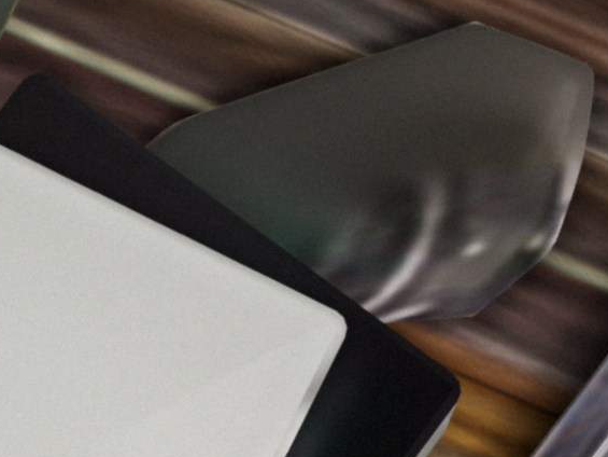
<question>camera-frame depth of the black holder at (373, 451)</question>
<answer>49.9 centimeters.</answer>
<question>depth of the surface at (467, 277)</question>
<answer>55.7 centimeters.</answer>
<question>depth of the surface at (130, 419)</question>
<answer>49.8 centimeters.</answer>
